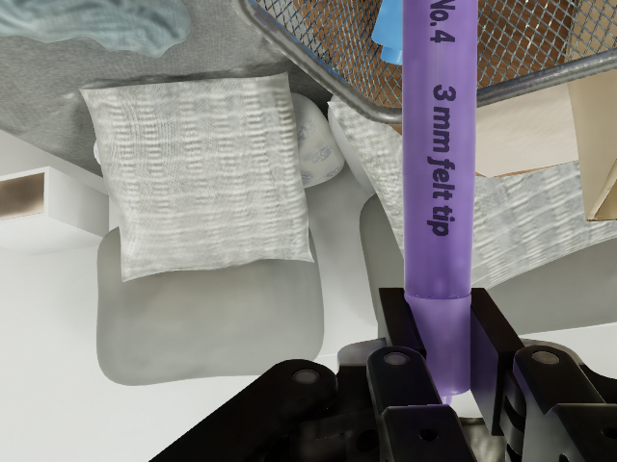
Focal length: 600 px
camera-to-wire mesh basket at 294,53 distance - 0.16 meters.
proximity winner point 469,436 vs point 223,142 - Point 223,142.
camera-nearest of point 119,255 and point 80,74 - Point 80,74.
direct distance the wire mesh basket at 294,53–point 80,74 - 1.14 meters.
